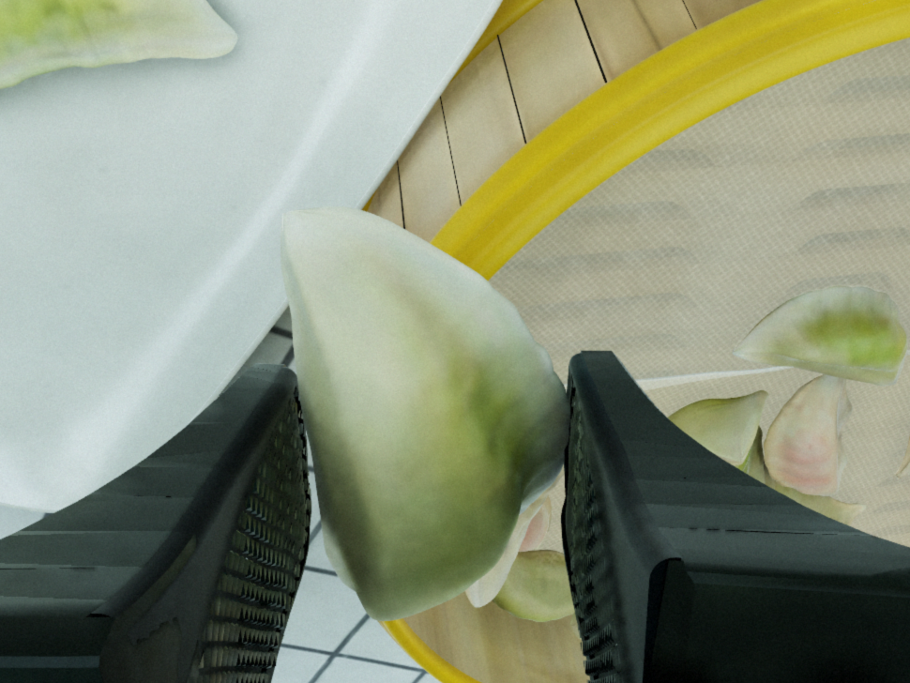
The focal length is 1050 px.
Question: Can I get the width of the green dumpling at (474, 435)?
A: 3 centimeters B: 5 centimeters C: 2 centimeters
Answer: A

Question: Please determine how far apart the pinkish dumpling at (817, 454) and the green dumpling at (474, 435) are.
A: 19 centimeters B: 12 centimeters
Answer: A

Question: distance camera the green dumpling at (474, 435)
A: 46 centimeters B: 24 centimeters C: 12 centimeters
Answer: C

